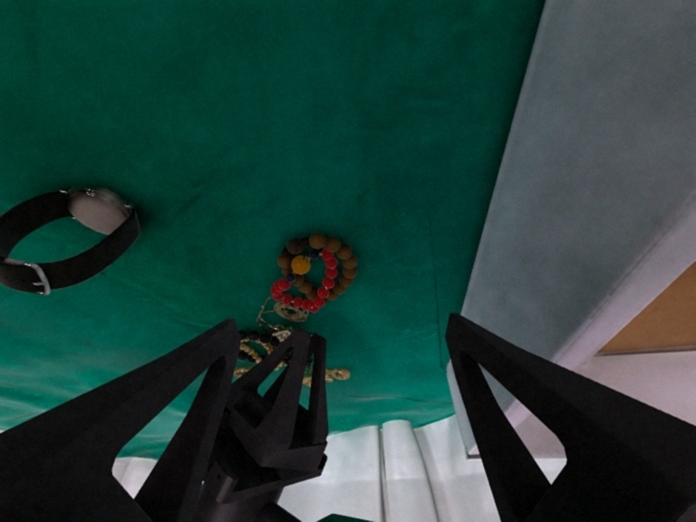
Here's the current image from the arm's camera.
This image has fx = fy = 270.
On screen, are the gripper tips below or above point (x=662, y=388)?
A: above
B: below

A

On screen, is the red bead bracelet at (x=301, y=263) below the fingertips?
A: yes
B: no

B

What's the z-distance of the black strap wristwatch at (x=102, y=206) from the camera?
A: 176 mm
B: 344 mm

A

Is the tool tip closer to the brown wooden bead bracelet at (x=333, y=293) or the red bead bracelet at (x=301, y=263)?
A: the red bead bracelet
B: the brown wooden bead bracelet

A

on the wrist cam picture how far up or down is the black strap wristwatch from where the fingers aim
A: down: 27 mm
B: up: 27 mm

B

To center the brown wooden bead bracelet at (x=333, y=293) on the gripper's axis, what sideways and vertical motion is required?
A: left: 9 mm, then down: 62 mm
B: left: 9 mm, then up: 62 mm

A

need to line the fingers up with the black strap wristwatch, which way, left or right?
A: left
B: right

A

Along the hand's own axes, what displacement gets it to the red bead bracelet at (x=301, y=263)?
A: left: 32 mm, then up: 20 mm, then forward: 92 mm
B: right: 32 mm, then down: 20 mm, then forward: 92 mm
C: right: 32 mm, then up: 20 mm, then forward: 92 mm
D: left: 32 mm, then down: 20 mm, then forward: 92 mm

D

